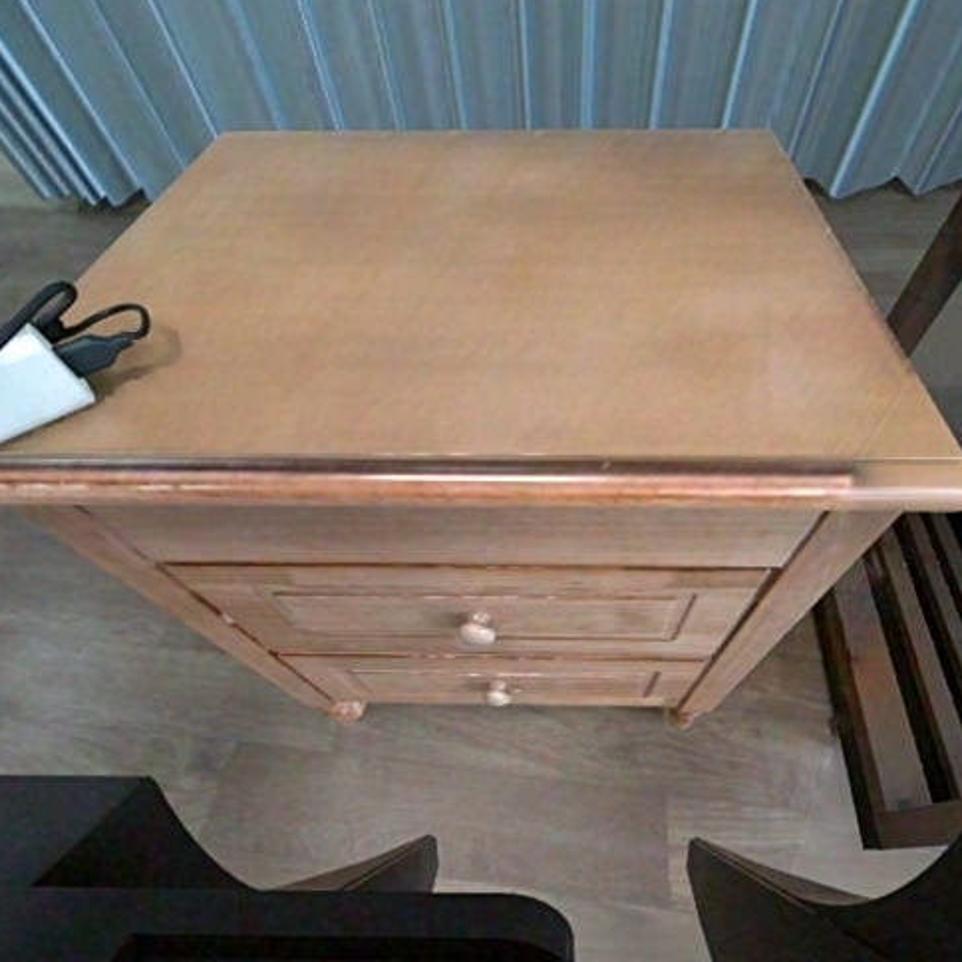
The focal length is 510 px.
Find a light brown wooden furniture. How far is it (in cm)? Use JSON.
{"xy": [392, 597], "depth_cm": 35.5}
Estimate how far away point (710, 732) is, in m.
0.66
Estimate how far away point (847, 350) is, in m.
0.27
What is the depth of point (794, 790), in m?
0.62
